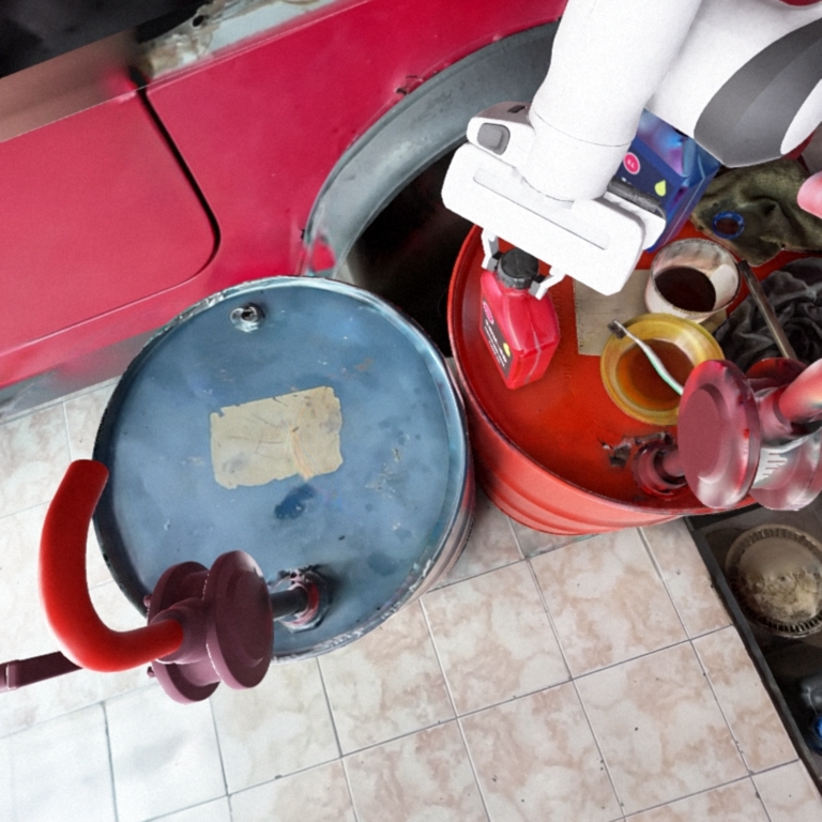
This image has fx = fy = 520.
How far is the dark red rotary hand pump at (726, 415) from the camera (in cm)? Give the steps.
Real size ≈ 12.6 cm
Edges: (726, 359), (726, 508)
Apparent size = 508 - 359 = 149 px
Distance = focal length · real size / apparent size = 520 · 12.6 / 149 = 44.0 cm
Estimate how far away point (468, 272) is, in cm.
79.8
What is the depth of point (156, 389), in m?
0.834
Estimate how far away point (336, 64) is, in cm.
70.8
